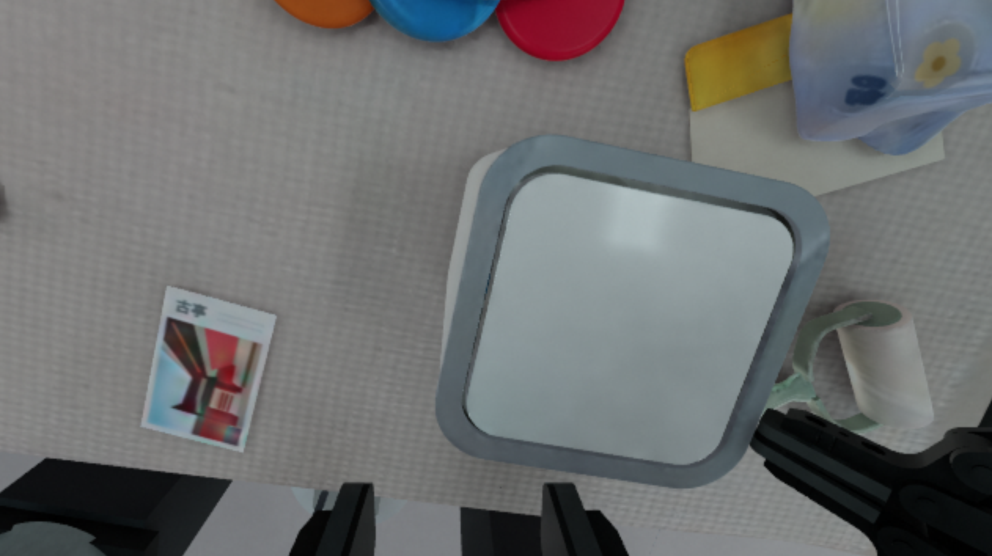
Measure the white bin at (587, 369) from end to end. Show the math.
True size ≈ 14.5 cm
Endpoints: (446, 281), (787, 350)
Size in pixels = sqrt((787 - 446)^2 + (350 - 281)^2) = 348 px
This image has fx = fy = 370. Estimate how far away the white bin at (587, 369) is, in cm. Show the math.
Distance = focal length * true size / size in pixels = 370 * 14.5 / 348 = 15.4 cm
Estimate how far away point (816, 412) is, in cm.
33.2
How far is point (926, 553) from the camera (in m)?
0.121
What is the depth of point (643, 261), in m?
0.144
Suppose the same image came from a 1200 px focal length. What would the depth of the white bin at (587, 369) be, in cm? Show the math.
Distance = focal length * true size / size in pixels = 1200 * 14.5 / 348 = 50.0 cm
